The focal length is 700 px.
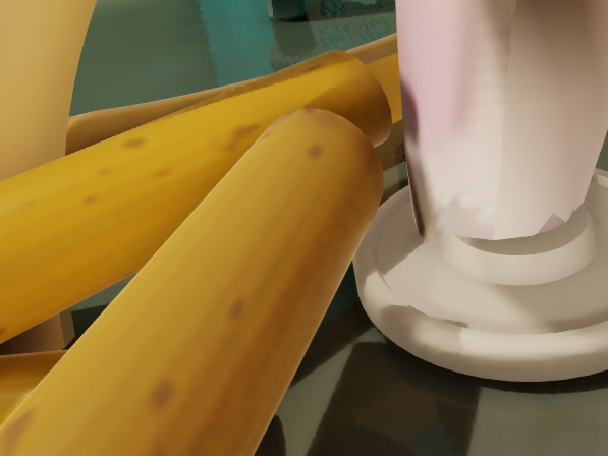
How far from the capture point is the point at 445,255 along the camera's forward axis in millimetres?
119

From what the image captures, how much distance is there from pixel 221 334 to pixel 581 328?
0.061m

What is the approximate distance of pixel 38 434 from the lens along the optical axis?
55 millimetres

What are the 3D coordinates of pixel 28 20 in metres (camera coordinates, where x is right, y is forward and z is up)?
(-0.039, 0.102, 0.029)

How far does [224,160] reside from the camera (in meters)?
0.105

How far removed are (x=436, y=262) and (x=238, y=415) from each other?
65mm

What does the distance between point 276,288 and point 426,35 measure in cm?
5.3

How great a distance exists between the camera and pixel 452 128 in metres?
0.107

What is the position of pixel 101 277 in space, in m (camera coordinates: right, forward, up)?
(-0.027, 0.098, -0.007)

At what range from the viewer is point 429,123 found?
0.111 metres

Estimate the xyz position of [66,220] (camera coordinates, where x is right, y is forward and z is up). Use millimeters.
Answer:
(-31, 94, 1)

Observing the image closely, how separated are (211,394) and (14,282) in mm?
41

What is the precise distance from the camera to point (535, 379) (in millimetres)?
100

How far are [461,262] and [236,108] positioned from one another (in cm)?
4.4

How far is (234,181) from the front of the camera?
8.4cm

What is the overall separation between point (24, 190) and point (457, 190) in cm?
6.4

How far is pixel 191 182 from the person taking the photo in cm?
10.2

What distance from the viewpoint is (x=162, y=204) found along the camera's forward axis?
3.94 inches
